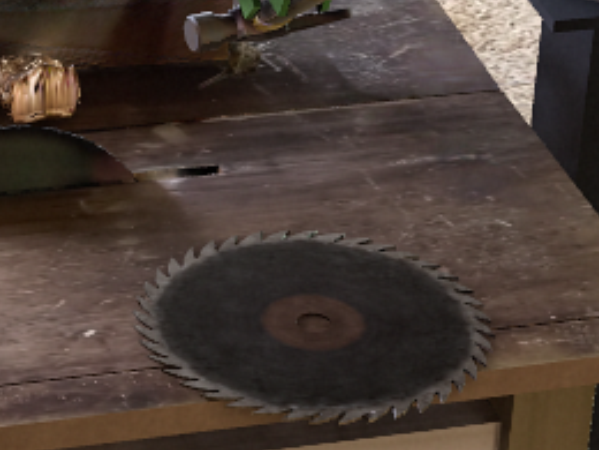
Range to the circular saw blade near column 367, row 363? (Unit: metres) Return JSON.
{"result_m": 3.02}

For this image, is the spot at column 203, row 282 less than 5 metres away from the camera? Return JSON.
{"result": true}

is the camera less than 1 metre away from the spot at column 459, row 370
Return JSON.
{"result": false}

Find out if the spot at column 217, row 287 is farther than 1.5 metres from the camera
Return JSON.
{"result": true}

What is the distance between the camera and the spot at column 254, row 402? (Unit: metres) Return JSON.
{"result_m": 2.96}

Estimate the camera's range to the spot at column 28, row 158. (Unit: metres) Return JSON.
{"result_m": 3.20}

how far away is the spot at column 86, row 63 from the camera in this shot
(Unit: metres) Return JSON.
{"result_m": 3.39}

